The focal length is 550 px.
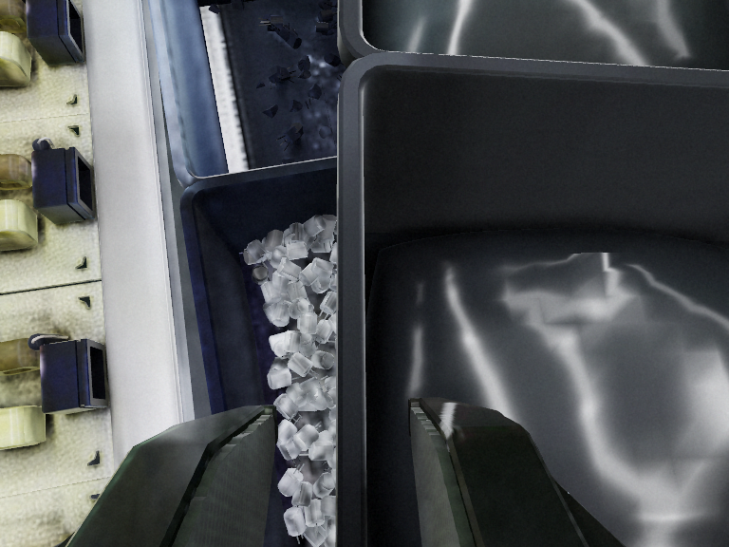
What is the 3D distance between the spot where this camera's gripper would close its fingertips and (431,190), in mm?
55

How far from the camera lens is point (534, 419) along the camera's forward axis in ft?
0.34

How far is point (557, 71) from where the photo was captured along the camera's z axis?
82 mm

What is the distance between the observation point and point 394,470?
4.31 inches

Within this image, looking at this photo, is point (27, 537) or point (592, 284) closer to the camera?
point (592, 284)

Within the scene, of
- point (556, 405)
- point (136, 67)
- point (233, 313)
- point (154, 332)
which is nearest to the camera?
point (556, 405)

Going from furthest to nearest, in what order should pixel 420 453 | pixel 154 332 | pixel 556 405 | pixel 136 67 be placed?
pixel 136 67 → pixel 154 332 → pixel 556 405 → pixel 420 453

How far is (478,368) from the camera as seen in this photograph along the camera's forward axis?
4.28 inches

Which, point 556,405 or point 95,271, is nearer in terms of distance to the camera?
point 556,405

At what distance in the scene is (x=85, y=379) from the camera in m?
0.17

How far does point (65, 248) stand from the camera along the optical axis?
0.19 m

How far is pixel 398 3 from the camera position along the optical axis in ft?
0.45

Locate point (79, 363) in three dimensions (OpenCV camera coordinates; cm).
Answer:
(-8.8, 2.8, 16.9)

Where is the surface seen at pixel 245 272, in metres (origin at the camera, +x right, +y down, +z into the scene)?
(-0.038, 0.000, 0.176)

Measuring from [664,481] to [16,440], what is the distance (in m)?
0.17

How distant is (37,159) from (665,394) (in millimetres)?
195

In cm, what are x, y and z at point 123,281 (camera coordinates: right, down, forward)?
(-8.3, 0.3, 19.0)

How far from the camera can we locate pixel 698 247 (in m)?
0.13

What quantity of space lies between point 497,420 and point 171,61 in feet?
0.45

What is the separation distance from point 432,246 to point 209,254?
59 millimetres

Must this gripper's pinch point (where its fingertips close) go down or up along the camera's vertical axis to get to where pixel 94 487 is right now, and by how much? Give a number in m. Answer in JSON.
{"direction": "down", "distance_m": 0.046}

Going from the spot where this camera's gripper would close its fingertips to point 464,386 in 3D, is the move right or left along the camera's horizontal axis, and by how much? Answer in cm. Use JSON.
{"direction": "right", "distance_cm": 2.2}

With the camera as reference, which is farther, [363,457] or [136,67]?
[136,67]

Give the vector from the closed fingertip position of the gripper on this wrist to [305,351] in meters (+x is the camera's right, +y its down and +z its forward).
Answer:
(-0.015, 0.001, 0.084)

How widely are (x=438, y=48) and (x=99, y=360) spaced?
0.471 feet

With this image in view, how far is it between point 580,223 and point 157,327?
0.453 feet

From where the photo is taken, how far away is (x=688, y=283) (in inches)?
4.70
